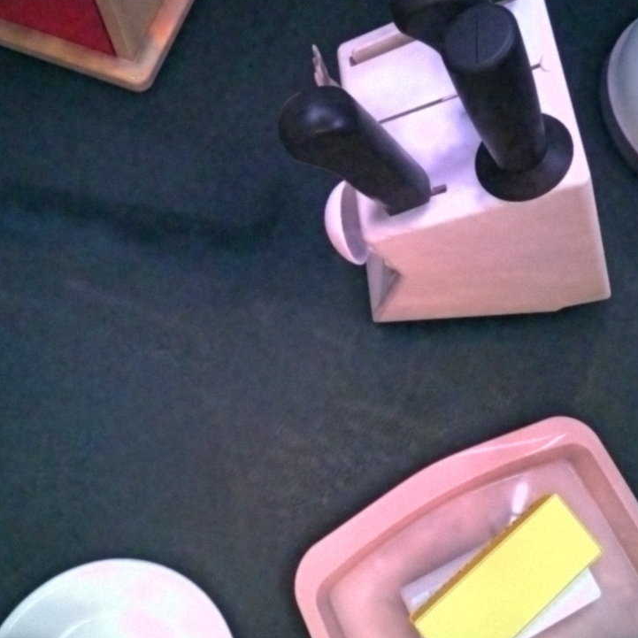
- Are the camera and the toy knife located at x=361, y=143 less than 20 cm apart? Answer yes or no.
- Yes.
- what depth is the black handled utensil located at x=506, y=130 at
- Depth: 12.6 cm.
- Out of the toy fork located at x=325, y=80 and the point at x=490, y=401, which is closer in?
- The toy fork located at x=325, y=80 is closest.
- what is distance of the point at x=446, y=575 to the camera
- The camera is 23.0 cm from the point at x=446, y=575.
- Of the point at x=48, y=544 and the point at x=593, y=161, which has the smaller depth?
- The point at x=48, y=544 sits closer.
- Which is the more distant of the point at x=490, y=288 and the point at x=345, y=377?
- The more distant is the point at x=345, y=377.
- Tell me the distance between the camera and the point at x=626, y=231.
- About 29.7 cm from the camera.
